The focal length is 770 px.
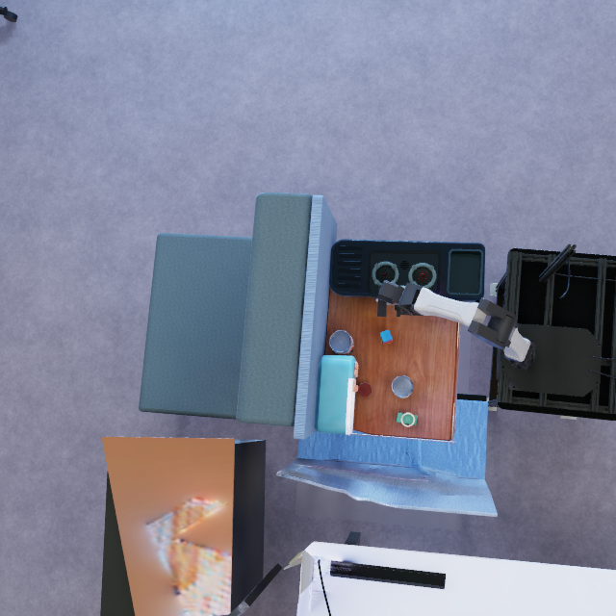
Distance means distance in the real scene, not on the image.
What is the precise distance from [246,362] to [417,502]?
0.639 metres

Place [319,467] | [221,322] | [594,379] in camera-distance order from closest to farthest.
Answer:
[594,379] < [319,467] < [221,322]

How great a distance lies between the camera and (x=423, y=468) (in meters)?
2.543

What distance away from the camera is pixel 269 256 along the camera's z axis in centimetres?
214.2

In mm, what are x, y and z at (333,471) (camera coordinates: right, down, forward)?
(80, 511, 2408)

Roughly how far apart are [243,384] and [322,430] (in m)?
0.285

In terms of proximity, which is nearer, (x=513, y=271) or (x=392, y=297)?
(x=392, y=297)

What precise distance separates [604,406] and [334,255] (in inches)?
36.29

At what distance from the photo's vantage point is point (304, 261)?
213.1 cm

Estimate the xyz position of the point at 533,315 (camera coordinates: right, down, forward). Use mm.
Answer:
(691, 22, 2352)

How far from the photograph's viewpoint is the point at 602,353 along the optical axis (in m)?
2.311

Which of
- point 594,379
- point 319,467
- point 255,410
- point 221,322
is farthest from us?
point 221,322

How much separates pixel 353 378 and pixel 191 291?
0.792 metres

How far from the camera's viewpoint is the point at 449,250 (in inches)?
92.13

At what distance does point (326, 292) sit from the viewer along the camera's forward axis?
2.366 m

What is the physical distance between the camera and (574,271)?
2.356 meters

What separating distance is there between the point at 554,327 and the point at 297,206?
2.770 feet

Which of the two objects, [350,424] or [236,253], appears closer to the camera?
[350,424]

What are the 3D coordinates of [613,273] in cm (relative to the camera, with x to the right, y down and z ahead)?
(93.0, -10.4, 234.0)

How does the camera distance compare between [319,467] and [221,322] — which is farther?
[221,322]

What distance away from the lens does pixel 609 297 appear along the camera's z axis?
2.331 metres

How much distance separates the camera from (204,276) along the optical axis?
9.028 feet

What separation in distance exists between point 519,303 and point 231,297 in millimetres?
991
